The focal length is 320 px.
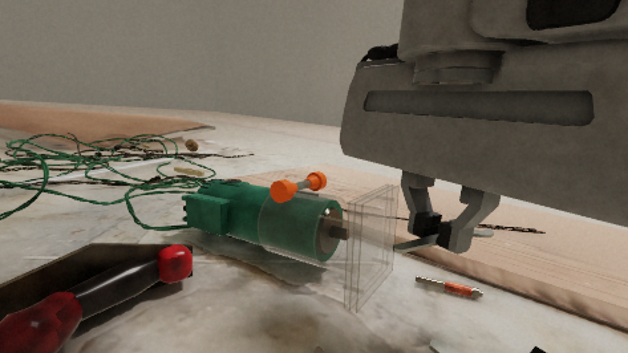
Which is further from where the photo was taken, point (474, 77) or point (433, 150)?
point (433, 150)

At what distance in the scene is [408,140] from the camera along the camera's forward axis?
21.9 cm

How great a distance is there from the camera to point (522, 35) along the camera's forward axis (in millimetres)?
145

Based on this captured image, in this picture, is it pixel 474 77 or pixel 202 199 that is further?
pixel 202 199

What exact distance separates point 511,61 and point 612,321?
266 mm

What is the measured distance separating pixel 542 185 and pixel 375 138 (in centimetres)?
11.4

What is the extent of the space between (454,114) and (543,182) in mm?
61

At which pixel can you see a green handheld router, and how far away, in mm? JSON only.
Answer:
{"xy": [329, 232], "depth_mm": 274}

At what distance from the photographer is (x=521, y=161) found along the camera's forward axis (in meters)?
0.162

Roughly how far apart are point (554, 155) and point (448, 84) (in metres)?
0.069

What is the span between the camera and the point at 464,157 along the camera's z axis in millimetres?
186

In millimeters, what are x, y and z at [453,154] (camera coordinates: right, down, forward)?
(83, -13, 192)

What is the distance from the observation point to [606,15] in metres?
0.123

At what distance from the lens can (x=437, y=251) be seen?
35.6 cm

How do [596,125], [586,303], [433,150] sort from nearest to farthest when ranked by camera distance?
[596,125], [433,150], [586,303]

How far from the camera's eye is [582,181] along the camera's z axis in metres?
0.142

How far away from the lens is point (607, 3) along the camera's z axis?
12.3 centimetres

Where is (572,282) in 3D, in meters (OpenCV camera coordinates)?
(0.244, 0.100, 0.304)
